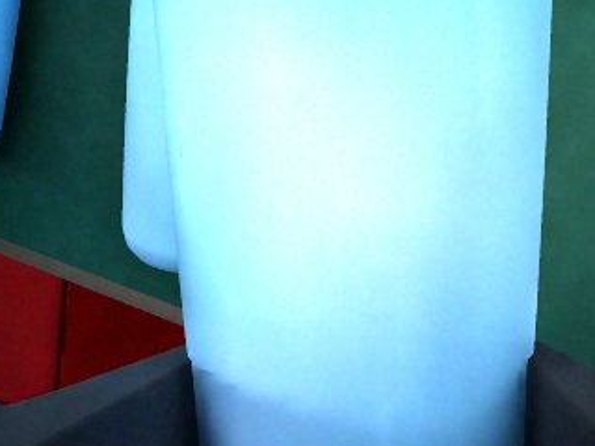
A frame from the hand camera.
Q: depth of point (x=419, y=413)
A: Around 8.7 cm.
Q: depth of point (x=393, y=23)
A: Around 7.8 cm.
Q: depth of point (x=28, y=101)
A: Around 27.3 cm.
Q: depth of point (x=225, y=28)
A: Around 8.2 cm.
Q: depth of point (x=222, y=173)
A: Around 8.6 cm.
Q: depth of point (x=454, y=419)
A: Around 8.9 cm.
